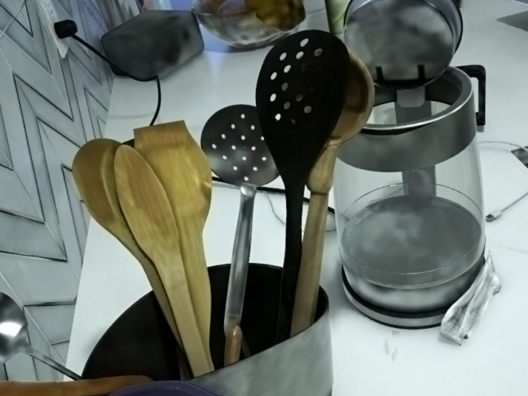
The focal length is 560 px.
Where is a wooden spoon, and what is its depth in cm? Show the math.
Pixel: (151, 227)
Endpoints: (121, 145), (210, 366)
Apparent size = sqrt((210 - 121)^2 + (366 - 145)^2) = 238 px
Physical size: about 20.5 cm
Depth = focal length * physical size / apparent size = 560 * 20.5 / 238 = 48.2 cm
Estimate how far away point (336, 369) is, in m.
0.574
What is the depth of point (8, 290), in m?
0.574
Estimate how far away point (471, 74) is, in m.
0.792
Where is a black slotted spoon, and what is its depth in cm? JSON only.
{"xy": [294, 168], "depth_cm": 43.6}
